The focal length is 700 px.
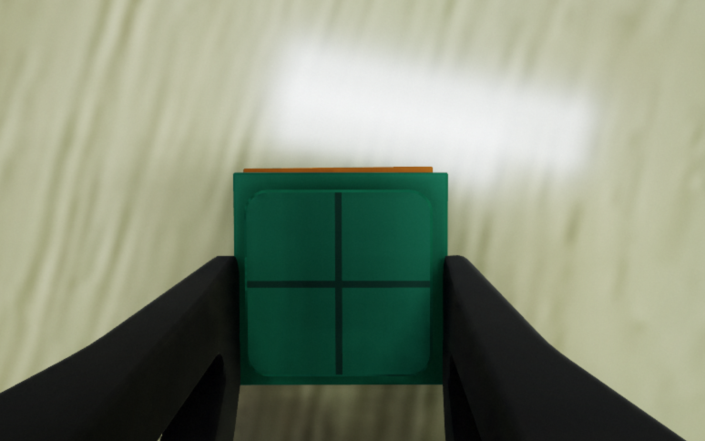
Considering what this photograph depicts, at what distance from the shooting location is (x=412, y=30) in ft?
0.474

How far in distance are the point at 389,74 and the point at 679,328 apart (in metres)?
0.081

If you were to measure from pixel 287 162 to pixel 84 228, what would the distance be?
0.147 feet

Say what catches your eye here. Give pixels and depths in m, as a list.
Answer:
- green square plate (332, 270): 0.099 m

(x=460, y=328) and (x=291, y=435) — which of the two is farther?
(x=291, y=435)

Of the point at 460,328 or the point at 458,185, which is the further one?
the point at 458,185

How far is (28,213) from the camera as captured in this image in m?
0.150

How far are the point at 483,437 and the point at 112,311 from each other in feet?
0.340

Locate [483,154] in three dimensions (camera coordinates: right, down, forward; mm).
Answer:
(27, -14, 145)

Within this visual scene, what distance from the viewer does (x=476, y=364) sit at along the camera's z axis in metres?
0.070

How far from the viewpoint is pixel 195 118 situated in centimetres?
14.8

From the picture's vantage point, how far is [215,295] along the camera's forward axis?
0.294 feet

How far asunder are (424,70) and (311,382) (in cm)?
7.1

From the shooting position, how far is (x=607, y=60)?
0.143 metres

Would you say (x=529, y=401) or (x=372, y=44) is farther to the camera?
(x=372, y=44)

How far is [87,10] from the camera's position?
0.487ft

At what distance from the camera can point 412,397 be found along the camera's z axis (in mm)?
147

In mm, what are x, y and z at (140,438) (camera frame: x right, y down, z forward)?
(-20, 21, 66)
